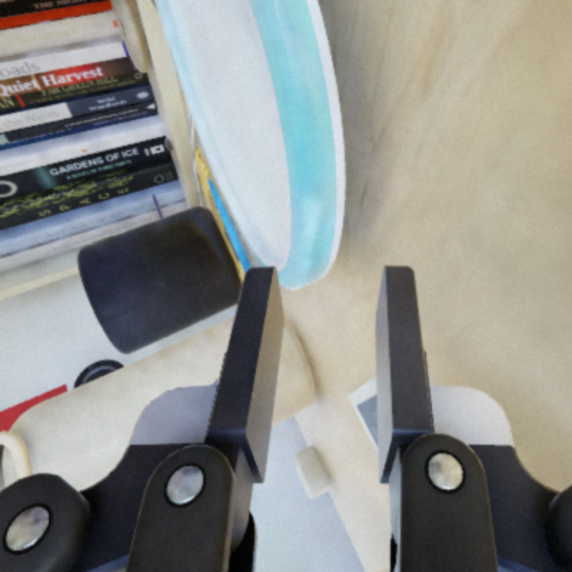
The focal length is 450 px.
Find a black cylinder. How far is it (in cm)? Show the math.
Pixel: (179, 291)
Edge pixels: (136, 227), (182, 328)
Apparent size = √((182 − 136)² + (328 − 227)²) = 111 px
Physical size ≈ 13.0 cm
Depth = focal length × physical size / apparent size = 450 × 13.0 / 111 = 52.7 cm
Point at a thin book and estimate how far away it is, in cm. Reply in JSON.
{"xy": [17, 136], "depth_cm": 46.7}
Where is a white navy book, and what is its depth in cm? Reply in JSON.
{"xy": [15, 122], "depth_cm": 45.5}
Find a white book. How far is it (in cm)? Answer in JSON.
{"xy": [63, 149], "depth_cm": 49.9}
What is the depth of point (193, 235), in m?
0.511
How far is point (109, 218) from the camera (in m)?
0.584
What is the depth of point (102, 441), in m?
0.285
